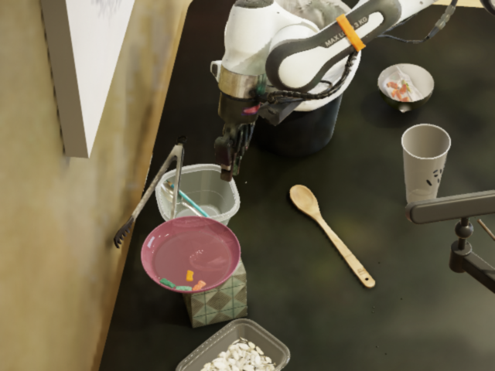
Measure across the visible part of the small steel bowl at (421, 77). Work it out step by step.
Real span ≈ 12.0 cm
Opposite edges: (378, 86), (433, 86)
Apparent span = 433 - 378 = 55 px
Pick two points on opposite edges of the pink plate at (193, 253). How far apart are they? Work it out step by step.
Real span ≈ 18.8 cm
Opposite edges: (140, 254), (240, 254)
Apparent span = 240 - 140 = 100 px
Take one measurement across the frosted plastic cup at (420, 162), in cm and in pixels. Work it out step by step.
Real span ≈ 8.3 cm
Opposite edges: (403, 164), (445, 161)
Apparent span = sqrt((445 - 403)^2 + (164 - 161)^2) = 42 px
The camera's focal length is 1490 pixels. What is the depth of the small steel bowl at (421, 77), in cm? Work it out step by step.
Distance = focal length * real span / apparent span = 1490 * 12.0 / 55 = 325.1 cm
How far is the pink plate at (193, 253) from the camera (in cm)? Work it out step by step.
Distance = focal length * real span / apparent span = 1490 * 18.8 / 100 = 280.1 cm
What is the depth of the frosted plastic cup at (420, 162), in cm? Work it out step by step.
Distance = focal length * real span / apparent span = 1490 * 8.3 / 42 = 294.5 cm
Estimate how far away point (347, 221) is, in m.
3.04
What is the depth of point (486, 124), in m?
3.22
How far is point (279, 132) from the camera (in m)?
3.10
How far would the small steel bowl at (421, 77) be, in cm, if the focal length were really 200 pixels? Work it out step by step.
Distance = focal length * real span / apparent span = 200 * 12.0 / 55 = 43.6 cm
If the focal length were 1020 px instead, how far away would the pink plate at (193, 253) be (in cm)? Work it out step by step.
Distance = focal length * real span / apparent span = 1020 * 18.8 / 100 = 191.8 cm
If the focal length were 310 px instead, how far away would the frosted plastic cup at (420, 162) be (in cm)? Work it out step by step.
Distance = focal length * real span / apparent span = 310 * 8.3 / 42 = 61.3 cm
